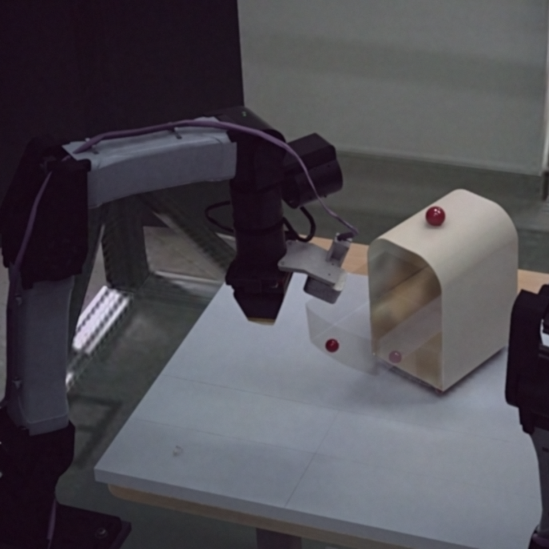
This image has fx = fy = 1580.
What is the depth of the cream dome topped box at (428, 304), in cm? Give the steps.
Physical size ≈ 21.1 cm
Endpoints: (379, 237), (474, 368)
Apparent size = sqrt((474 - 379)^2 + (368 - 237)^2) = 162 px
Distance = focal length * physical size / apparent size = 1580 * 21.1 / 162 = 205.8 cm
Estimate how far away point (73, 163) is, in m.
1.588
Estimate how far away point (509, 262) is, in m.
2.013
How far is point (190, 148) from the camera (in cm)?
166.6
